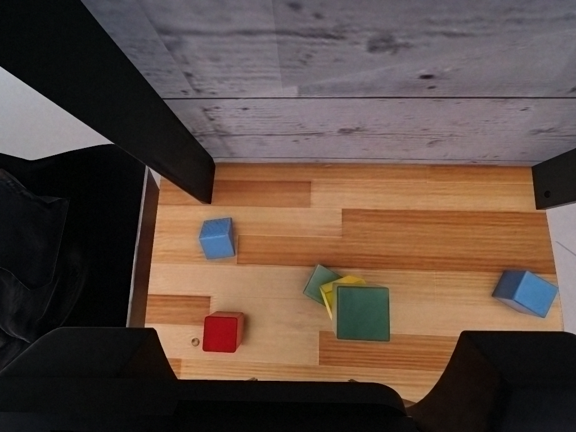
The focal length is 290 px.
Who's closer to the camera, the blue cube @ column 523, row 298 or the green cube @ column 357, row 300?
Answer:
the green cube
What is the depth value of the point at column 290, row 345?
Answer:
10.8 inches
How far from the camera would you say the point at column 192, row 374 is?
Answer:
10.8 inches
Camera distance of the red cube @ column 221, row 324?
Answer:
9.9 inches
